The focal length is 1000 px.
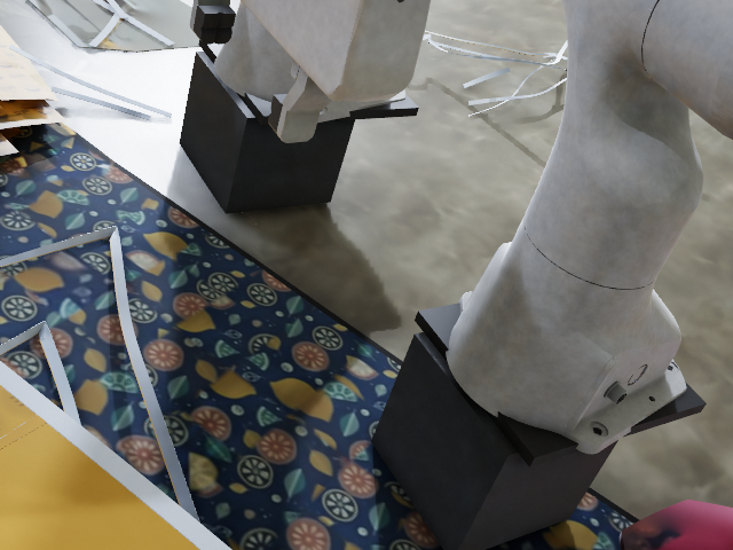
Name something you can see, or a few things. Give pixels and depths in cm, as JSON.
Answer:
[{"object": "white strip", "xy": [140, 371], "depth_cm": 87.9}]

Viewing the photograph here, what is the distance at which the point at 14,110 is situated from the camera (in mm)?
1113

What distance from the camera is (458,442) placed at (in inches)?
32.50

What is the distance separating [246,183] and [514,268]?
1.460ft

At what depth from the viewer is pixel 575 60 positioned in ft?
2.24

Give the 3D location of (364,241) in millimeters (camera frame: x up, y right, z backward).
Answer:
(40, -2, -1181)

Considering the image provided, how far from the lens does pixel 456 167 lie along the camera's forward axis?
137.8cm

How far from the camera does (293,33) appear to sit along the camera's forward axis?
0.42 m

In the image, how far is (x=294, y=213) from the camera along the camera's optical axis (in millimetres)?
1180

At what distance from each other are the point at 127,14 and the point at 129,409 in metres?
0.74

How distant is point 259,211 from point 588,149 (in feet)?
1.80

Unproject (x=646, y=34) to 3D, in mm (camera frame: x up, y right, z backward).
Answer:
(152, 177, -633)

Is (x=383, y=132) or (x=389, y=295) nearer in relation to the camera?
(x=389, y=295)

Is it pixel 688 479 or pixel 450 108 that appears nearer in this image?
pixel 688 479

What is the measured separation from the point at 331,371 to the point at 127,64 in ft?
1.87

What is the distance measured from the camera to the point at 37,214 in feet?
3.41

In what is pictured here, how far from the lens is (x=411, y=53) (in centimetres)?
40.4

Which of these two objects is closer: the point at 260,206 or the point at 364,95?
the point at 364,95
